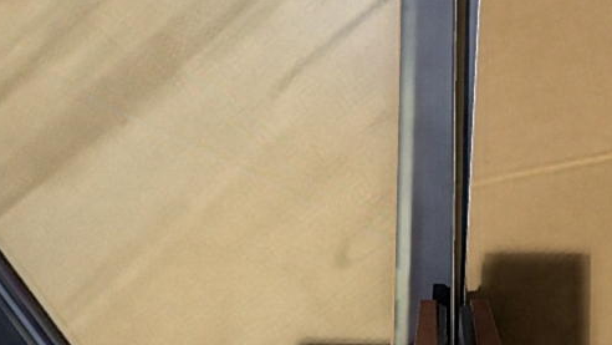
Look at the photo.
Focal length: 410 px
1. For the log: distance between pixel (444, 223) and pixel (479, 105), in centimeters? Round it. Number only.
4
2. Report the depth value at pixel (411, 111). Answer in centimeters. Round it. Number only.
11
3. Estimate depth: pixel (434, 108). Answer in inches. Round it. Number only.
4
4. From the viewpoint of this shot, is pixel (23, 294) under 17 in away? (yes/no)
yes
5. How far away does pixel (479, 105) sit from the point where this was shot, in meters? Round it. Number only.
0.10
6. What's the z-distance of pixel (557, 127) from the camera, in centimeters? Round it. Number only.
9
